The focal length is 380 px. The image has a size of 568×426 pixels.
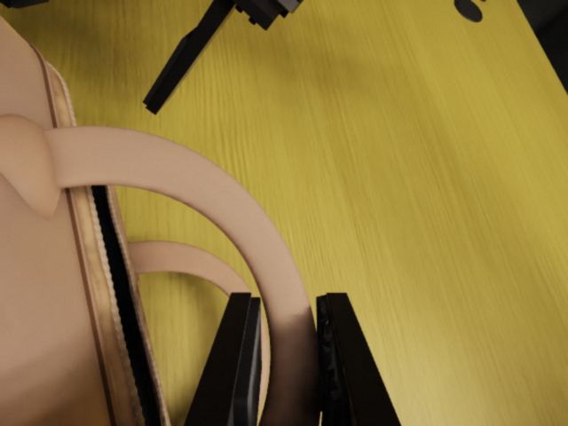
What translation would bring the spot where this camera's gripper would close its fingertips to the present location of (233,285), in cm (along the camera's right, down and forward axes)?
(-3.5, 0.9, 13.1)

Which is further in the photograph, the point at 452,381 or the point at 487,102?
the point at 487,102

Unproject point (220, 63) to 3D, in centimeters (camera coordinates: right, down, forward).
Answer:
(-6.8, -15.9, 40.8)

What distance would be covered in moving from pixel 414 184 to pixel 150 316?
1.002ft

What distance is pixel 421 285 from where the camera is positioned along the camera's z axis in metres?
0.38

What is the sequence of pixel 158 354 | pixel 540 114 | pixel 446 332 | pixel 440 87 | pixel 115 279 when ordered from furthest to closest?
pixel 540 114
pixel 440 87
pixel 446 332
pixel 158 354
pixel 115 279

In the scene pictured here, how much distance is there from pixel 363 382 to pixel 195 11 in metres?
0.45

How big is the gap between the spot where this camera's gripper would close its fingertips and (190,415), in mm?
56

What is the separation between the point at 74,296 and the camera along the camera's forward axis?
122mm

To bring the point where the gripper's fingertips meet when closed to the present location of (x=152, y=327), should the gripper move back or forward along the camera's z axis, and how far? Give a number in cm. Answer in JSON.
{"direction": "forward", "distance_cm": 15.7}

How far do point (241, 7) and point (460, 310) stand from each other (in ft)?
1.12

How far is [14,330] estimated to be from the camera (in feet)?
0.32

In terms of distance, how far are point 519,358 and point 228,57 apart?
0.43 metres

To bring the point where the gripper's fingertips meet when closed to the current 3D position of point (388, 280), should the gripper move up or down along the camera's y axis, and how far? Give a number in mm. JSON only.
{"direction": "down", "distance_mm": 25}

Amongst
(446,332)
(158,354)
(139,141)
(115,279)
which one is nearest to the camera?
(139,141)

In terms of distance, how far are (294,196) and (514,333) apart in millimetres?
266

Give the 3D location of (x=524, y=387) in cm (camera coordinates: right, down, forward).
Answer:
(23.3, 16.8, 36.9)

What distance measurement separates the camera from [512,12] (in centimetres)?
68.1

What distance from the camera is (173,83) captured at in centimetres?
20.8

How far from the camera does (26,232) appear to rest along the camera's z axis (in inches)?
4.30

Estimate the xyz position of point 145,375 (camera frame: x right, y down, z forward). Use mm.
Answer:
(-79, 93, 220)

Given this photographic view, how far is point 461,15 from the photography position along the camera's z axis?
0.62 m

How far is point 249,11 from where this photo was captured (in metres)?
0.18

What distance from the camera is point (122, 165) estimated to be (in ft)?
0.41

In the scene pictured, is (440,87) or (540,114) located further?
(540,114)

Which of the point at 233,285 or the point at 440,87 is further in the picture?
the point at 440,87

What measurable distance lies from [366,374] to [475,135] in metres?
0.50
